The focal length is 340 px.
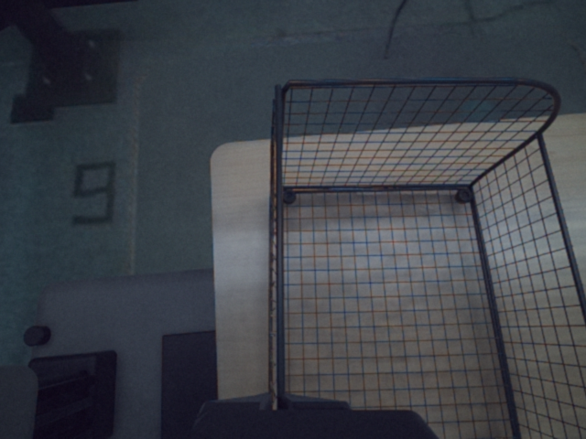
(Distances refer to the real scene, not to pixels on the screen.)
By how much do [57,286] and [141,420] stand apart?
0.337 metres

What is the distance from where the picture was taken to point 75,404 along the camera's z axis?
0.529m

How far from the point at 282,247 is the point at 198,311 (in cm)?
60.1

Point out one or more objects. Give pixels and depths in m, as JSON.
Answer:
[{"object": "black wire basket", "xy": [461, 195], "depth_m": 0.355}]

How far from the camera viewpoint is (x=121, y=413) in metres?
0.649

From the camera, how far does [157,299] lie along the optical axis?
716 millimetres

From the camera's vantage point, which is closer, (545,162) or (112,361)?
(545,162)

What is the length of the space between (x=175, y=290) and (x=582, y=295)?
667 millimetres

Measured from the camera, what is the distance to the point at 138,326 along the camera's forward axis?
27.48 inches

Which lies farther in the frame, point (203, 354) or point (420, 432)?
point (203, 354)

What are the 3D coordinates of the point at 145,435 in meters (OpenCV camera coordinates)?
(-0.284, 0.414, 0.640)

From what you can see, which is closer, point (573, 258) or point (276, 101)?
point (276, 101)

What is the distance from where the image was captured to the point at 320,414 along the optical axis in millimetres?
105

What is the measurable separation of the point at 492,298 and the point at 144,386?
642 mm

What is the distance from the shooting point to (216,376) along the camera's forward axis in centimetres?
67.1

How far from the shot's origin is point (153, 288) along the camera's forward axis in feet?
2.370

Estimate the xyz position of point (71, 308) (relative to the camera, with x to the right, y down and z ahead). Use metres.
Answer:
(-0.471, 0.190, 0.703)

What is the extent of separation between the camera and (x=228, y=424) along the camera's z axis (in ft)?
0.328
